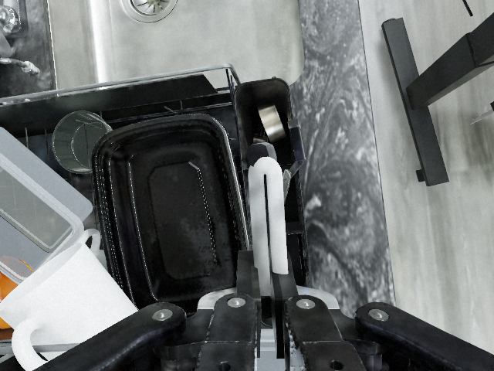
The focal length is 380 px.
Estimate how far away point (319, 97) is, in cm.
55.5
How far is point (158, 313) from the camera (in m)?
0.099
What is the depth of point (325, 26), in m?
0.555
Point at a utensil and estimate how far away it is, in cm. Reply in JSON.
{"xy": [268, 176], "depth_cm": 12.8}
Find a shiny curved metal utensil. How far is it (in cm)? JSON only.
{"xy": [267, 115], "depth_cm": 43.9}
